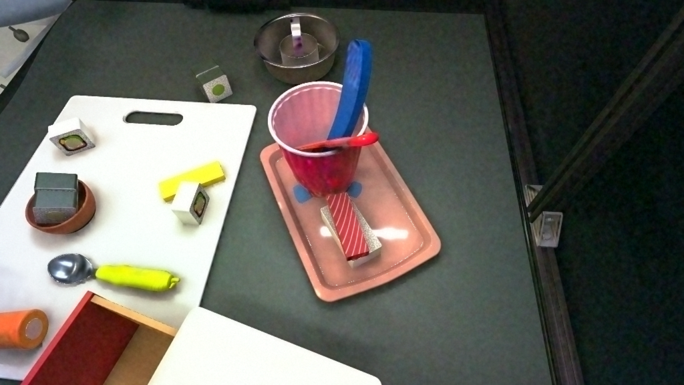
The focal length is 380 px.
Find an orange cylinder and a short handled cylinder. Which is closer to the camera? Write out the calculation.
Orange cylinder: pixel (19, 323), depth ~ 35.2 cm
Short handled cylinder: pixel (300, 44), depth ~ 52.6 cm
Compare the depths: 35.2 < 52.6
Closer: orange cylinder
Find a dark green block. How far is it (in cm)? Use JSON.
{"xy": [43, 178], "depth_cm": 41.2}
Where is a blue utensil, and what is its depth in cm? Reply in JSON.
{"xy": [359, 89], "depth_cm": 36.7}
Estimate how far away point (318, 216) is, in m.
0.445
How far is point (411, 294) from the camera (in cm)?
39.7
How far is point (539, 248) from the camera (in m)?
0.399
